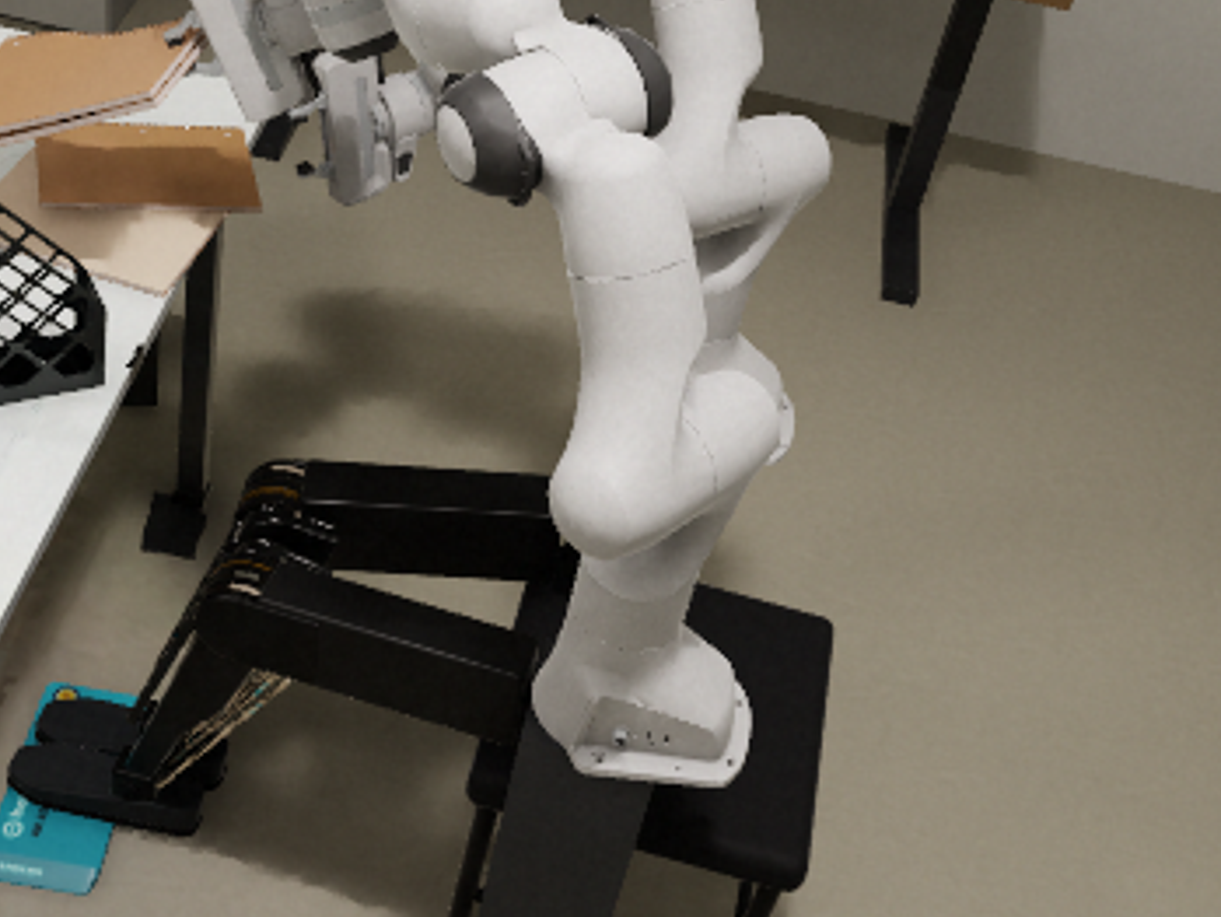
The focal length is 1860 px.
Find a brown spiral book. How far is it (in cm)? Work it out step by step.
Location: (120, 180)
Edges: (38, 164), (251, 169)
Span in pixels = √((251 - 38)² + (169 - 164)²) = 213 px
True span ≈ 26.0 cm
Depth = focal length × true span / span in pixels = 1860 × 26.0 / 213 = 227.0 cm
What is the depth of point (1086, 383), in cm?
359.2
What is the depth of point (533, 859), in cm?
195.0
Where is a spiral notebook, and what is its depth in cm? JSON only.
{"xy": [26, 75], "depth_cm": 206.6}
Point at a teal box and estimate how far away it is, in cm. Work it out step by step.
Location: (82, 848)
Edges: (31, 888), (59, 812)
Span in pixels = √((59 - 31)² + (888 - 812)²) = 81 px
True span ≈ 10.9 cm
Depth = focal length × true span / span in pixels = 1860 × 10.9 / 81 = 250.3 cm
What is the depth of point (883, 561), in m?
3.114
